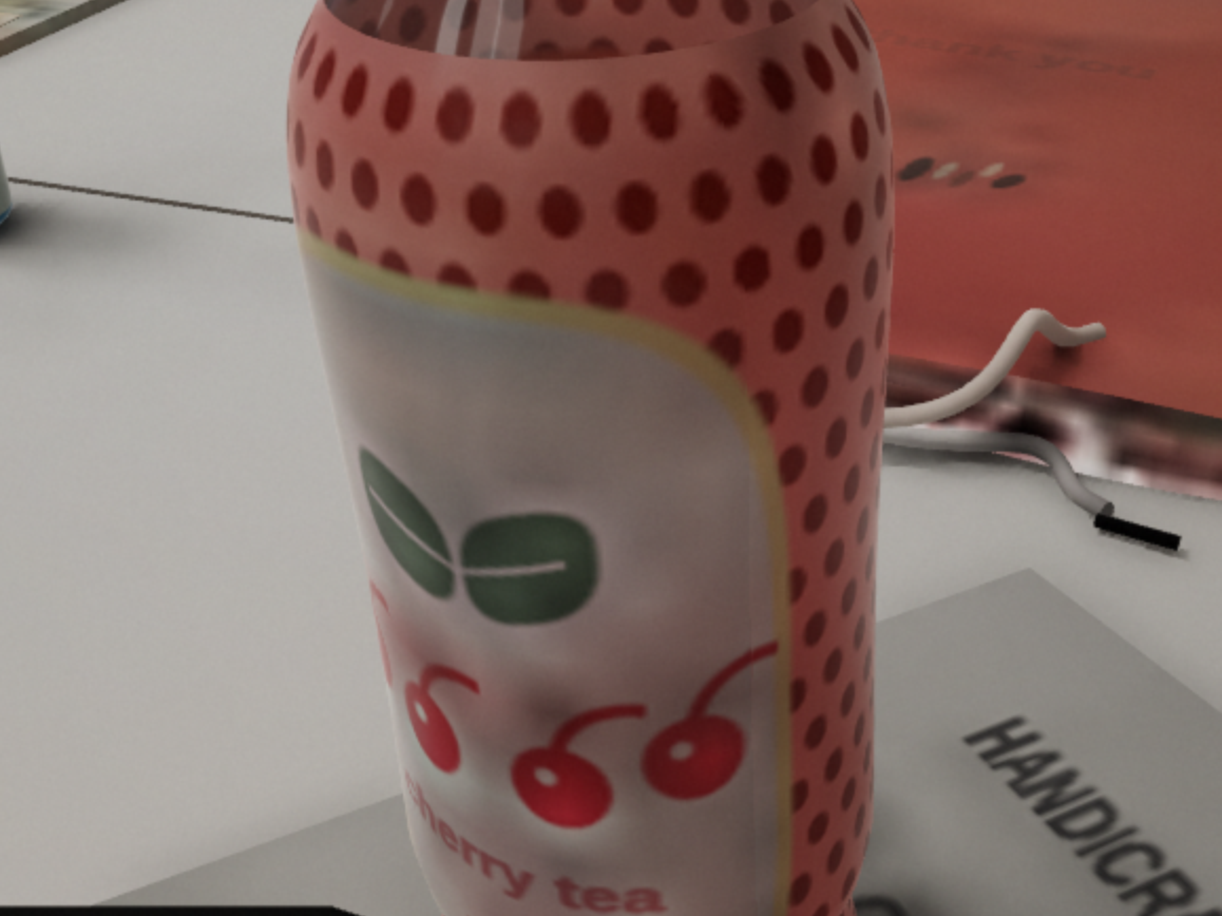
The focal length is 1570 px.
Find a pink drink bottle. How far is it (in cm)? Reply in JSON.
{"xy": [600, 104], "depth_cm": 13.3}
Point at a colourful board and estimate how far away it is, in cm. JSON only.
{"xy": [39, 1], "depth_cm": 67.7}
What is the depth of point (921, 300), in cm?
41.2
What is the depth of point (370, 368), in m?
0.151
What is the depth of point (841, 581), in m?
0.170
